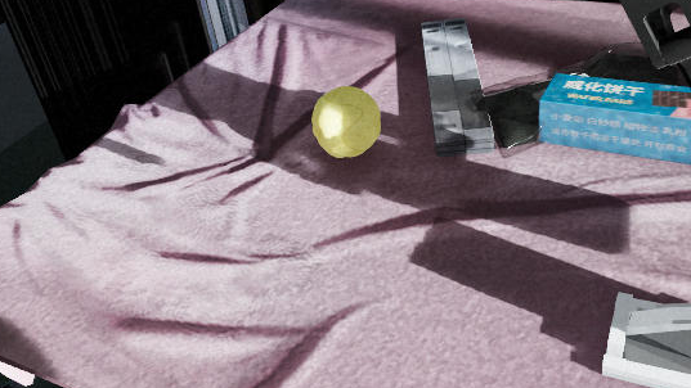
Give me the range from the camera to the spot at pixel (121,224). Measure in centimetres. 67.2 cm.
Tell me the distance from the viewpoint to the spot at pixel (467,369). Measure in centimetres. 48.9 cm.
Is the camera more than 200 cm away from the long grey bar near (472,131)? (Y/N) N.
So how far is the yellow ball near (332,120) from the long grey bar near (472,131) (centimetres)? 13.6 cm.
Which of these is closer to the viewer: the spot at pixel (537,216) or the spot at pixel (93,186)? The spot at pixel (537,216).
